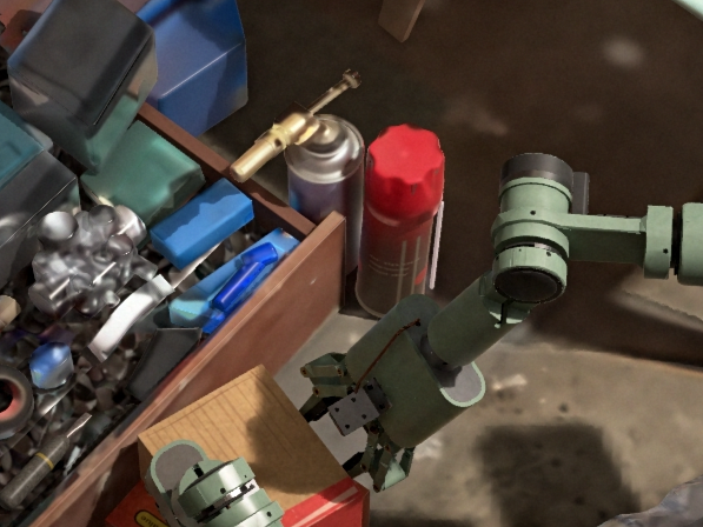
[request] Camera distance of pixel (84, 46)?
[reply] Approximately 2.55 m
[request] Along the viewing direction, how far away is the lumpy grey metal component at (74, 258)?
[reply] Approximately 2.50 m
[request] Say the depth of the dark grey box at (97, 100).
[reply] Approximately 2.52 m
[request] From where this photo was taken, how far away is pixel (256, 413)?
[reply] Approximately 2.40 m
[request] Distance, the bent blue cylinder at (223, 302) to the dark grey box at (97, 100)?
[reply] Approximately 0.21 m
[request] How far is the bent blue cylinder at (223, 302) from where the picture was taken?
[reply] Approximately 2.50 m
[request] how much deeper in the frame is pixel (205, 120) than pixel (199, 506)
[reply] Approximately 0.73 m
